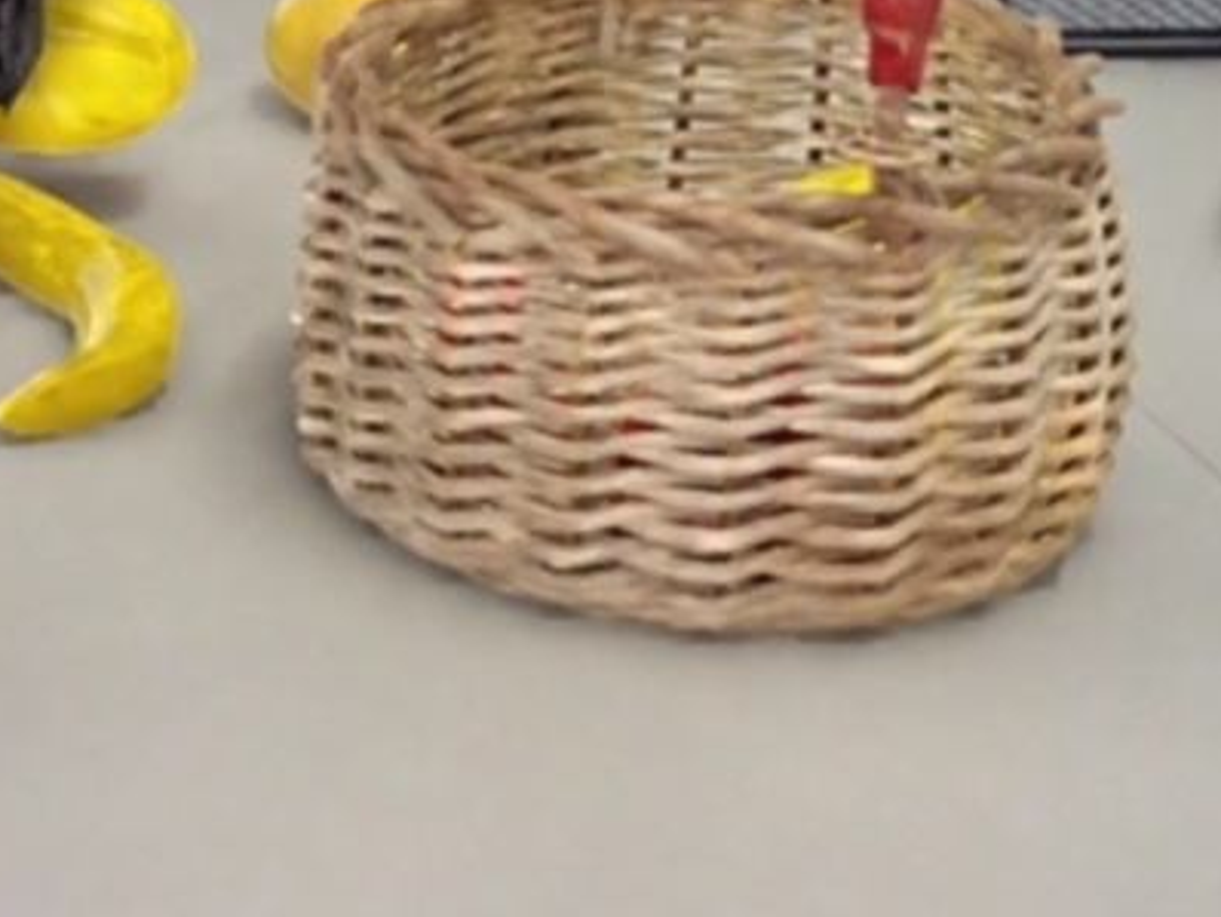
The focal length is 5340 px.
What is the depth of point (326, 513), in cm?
127.9
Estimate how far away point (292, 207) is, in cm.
148.5
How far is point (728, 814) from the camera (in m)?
1.14
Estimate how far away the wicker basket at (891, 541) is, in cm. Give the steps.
True span ≈ 17.5 cm
Opposite edges: (350, 18), (1049, 18)
Span in pixels = 1049 − 350 = 699 px
Depth = focal length × true span ÷ span in pixels = 5340 × 17.5 ÷ 699 = 133.7 cm
